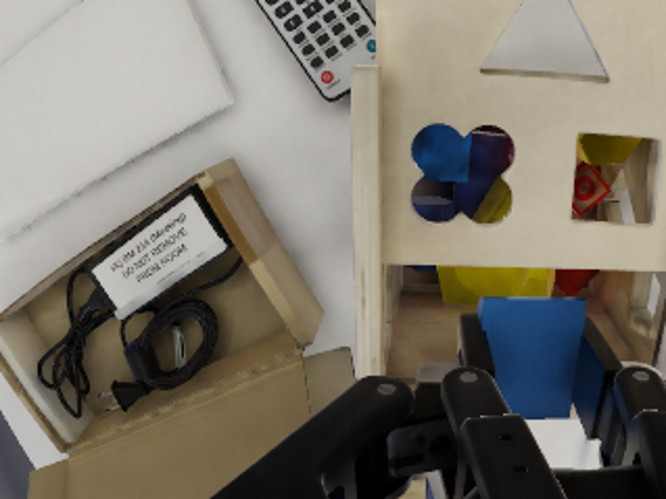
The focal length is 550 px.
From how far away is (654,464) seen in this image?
77 mm

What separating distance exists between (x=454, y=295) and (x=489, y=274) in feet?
0.078

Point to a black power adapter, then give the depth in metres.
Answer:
[201, 239], 0.335 metres

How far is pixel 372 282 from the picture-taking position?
0.206m

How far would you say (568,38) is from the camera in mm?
289

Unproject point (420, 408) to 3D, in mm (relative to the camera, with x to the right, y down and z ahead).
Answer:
(19, 35, 116)

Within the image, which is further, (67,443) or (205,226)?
(67,443)

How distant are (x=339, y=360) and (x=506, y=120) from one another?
169mm

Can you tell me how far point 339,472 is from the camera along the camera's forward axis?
3.76 inches

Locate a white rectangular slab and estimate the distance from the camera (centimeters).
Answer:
(113,90), 34.2 centimeters

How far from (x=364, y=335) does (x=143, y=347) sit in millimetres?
229

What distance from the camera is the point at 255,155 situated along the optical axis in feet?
1.137

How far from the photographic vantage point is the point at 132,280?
0.354 meters

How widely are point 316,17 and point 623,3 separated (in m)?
0.174

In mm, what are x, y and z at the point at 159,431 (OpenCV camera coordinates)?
(-124, 125, 363)

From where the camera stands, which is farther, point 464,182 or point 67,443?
point 67,443

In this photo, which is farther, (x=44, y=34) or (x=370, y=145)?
(x=44, y=34)

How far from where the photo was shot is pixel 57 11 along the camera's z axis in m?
0.341

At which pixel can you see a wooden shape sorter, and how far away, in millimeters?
(431, 80), 191 millimeters

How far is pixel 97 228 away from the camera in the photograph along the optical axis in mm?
385
